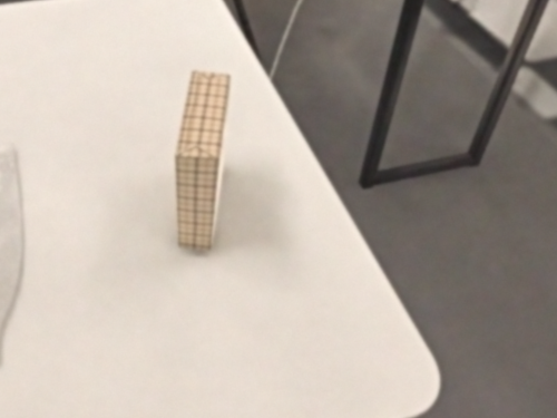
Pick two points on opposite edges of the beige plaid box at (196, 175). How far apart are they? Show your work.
Physical size: about 14.0 cm
Opposite edges: (189, 248), (208, 72)
Size in the image = sqrt((208 - 189)^2 + (248 - 72)^2) = 177 px
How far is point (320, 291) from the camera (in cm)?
48.3
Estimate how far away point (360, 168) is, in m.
1.70
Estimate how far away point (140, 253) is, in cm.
50.9
